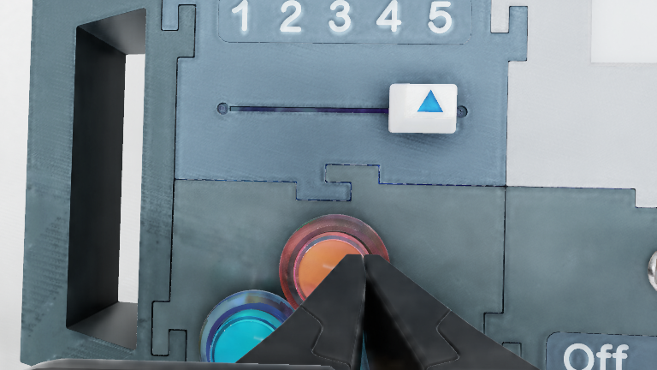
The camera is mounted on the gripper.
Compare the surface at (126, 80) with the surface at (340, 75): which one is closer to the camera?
The surface at (340, 75).
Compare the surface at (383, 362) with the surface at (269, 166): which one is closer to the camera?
The surface at (383, 362).
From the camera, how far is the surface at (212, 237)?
0.129 meters.
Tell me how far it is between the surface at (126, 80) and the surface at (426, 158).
0.170 meters.
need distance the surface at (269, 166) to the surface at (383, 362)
0.069 meters.
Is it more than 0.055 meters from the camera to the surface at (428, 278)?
Yes.
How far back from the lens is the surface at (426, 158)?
0.126 meters.
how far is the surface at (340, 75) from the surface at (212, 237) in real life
0.063 meters.
